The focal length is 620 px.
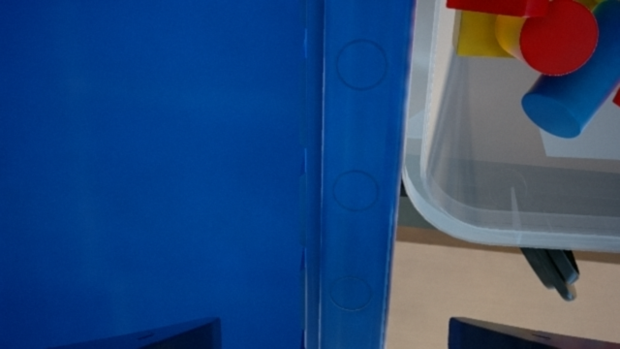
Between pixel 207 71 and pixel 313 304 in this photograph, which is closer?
pixel 313 304

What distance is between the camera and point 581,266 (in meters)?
0.425

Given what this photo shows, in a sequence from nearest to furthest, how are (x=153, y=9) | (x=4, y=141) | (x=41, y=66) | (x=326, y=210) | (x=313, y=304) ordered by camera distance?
(x=326, y=210) → (x=313, y=304) → (x=153, y=9) → (x=41, y=66) → (x=4, y=141)

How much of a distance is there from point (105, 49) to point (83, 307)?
0.201 metres

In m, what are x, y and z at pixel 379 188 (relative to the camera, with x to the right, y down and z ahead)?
(0.016, 0.003, 0.142)

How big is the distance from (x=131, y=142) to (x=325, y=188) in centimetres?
25.9

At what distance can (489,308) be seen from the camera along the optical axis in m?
0.456

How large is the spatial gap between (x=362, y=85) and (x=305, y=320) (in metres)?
0.081

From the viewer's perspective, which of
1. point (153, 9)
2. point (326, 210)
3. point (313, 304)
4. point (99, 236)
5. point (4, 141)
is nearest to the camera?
point (326, 210)

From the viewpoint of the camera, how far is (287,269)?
410mm

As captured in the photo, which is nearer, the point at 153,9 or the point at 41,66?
the point at 153,9

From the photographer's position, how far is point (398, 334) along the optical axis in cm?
48.1

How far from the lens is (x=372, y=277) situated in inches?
6.08

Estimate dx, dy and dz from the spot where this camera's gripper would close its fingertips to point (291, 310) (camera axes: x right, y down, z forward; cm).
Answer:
(-2.0, 4.9, 24.7)

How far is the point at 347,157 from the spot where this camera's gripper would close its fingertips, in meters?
0.064

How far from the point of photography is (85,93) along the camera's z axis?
365mm

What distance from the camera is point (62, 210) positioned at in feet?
1.341

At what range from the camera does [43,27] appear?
34.8 centimetres

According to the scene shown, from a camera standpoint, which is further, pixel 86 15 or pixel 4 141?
pixel 4 141

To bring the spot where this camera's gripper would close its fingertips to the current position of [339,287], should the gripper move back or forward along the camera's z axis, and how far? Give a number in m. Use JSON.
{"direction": "back", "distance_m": 0.023}

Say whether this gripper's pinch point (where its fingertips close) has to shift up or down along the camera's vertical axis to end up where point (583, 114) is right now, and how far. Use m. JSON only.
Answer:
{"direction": "up", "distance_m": 0.069}

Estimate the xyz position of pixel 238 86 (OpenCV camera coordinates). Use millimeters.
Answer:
(-41, -50, 351)

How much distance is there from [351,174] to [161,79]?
0.240 metres

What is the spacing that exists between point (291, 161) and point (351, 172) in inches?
9.10

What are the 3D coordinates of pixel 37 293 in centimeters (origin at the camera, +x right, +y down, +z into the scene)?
(-19.8, 8.6, 44.8)

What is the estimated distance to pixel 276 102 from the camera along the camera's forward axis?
353 mm

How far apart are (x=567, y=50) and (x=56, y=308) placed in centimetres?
38.8
